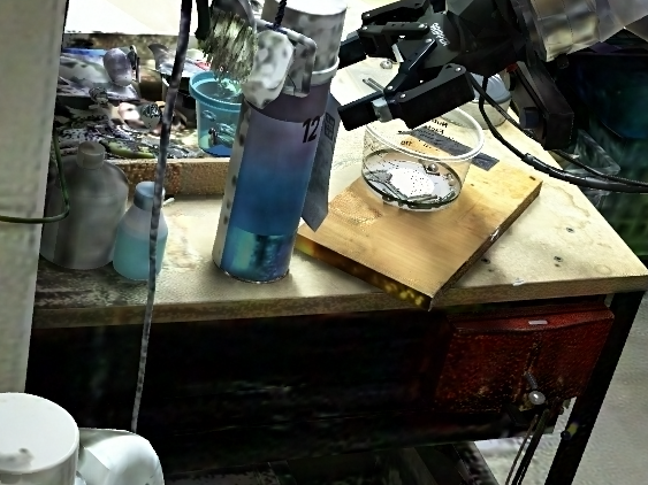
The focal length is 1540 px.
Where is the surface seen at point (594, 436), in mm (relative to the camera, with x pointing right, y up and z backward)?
(479, -343, -2710)

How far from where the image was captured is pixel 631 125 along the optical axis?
2830mm

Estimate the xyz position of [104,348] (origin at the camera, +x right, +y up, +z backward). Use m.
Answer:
(-0.184, -0.089, -1.292)

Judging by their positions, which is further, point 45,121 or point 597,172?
point 597,172

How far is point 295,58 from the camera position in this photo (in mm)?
1151

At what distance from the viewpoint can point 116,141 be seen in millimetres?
1384

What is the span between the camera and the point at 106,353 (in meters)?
1.296

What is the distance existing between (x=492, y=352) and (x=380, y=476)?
744 millimetres

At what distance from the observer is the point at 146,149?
138.3 cm

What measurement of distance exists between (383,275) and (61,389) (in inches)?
11.41

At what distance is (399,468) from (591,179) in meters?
0.751

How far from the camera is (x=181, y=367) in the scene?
1.334 m

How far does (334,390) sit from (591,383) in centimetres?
27.0

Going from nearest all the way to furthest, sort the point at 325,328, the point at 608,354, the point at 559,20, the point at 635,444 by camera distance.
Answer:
the point at 559,20
the point at 325,328
the point at 608,354
the point at 635,444

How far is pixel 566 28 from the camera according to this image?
1.202m

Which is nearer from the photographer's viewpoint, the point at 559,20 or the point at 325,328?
the point at 559,20

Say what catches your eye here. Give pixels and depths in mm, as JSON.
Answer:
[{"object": "tall canister", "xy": [274, 168], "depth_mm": 1247}, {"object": "brush", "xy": [233, 29], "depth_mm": 1071}, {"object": "wooden board", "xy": [360, 230], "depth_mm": 1375}]

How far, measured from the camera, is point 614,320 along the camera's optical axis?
146.7 centimetres
